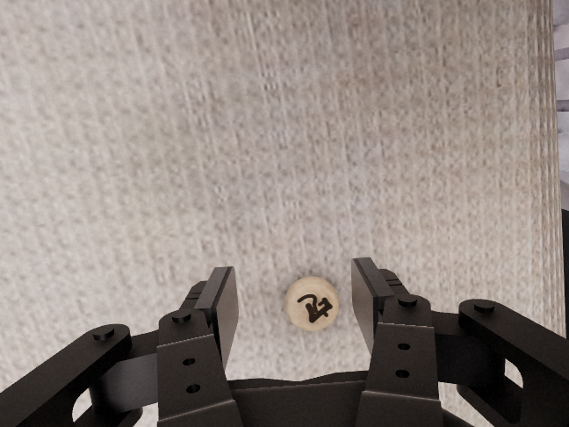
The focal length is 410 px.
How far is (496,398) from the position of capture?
0.099 metres

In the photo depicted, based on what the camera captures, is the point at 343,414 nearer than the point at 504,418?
Yes

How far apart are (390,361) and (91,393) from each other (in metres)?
0.075

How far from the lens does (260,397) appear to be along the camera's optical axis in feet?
0.259

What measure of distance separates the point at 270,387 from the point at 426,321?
42mm

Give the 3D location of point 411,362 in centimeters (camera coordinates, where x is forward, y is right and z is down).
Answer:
(7.6, 2.4, 2.8)

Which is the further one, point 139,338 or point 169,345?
point 139,338

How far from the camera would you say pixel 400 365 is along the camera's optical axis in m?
0.075

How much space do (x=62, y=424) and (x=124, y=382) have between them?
1.9 cm

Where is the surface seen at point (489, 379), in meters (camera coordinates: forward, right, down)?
(0.102, 0.052, 0.042)

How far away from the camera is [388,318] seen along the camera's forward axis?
0.337ft

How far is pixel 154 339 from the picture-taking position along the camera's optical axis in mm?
112

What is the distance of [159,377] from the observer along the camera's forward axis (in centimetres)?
7.8

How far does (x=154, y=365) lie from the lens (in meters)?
0.106

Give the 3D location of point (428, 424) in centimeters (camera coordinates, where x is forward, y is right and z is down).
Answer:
(5.7, 2.0, 3.0)

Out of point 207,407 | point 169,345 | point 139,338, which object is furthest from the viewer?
point 139,338

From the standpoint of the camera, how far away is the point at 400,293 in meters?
0.128

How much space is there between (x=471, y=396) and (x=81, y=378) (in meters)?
0.093

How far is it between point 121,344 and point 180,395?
38mm

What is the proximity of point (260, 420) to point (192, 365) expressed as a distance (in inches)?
0.67

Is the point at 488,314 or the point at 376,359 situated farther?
the point at 488,314

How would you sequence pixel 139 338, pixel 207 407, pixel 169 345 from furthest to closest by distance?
pixel 139 338 → pixel 169 345 → pixel 207 407

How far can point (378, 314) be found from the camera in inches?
4.65
